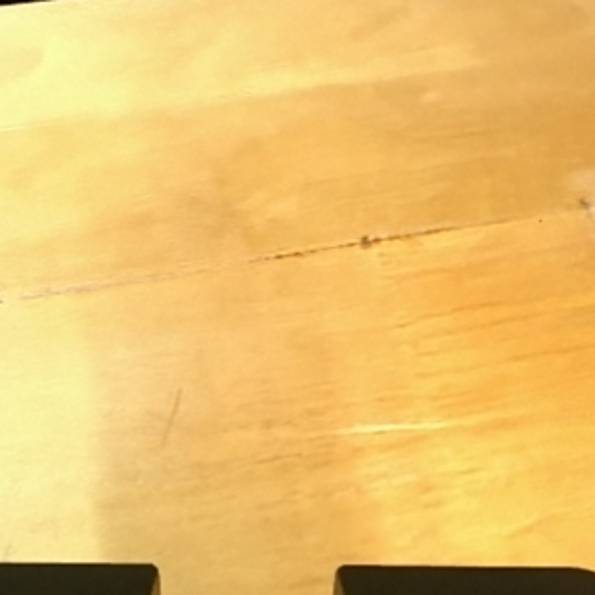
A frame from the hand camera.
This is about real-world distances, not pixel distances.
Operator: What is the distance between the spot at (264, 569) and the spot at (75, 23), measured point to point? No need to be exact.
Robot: 24 cm
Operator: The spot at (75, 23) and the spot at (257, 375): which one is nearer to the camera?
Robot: the spot at (257, 375)
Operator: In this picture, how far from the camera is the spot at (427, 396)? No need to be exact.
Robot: 25 cm
